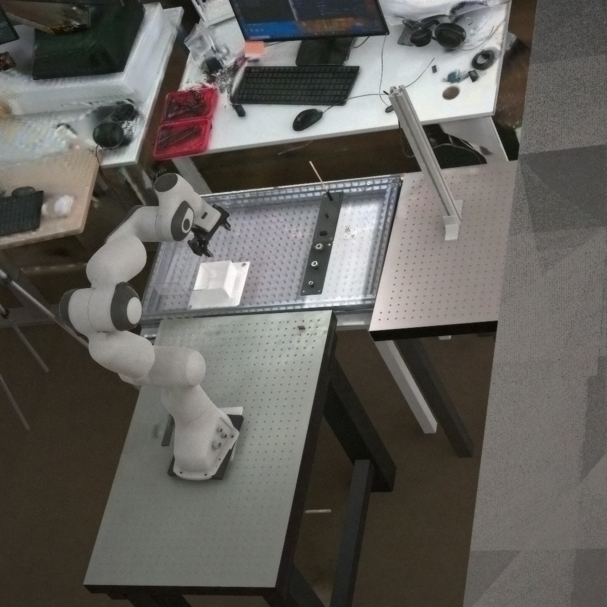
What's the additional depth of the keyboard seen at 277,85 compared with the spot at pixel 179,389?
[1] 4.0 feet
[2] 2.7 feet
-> [1] 4.0 feet
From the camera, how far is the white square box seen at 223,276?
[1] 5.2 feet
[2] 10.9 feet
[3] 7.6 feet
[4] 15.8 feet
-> [4] 15.8 feet
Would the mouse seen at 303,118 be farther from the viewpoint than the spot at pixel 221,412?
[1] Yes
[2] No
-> [1] Yes
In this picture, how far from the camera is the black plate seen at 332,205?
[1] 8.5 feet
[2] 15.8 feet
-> [2] 15.8 feet
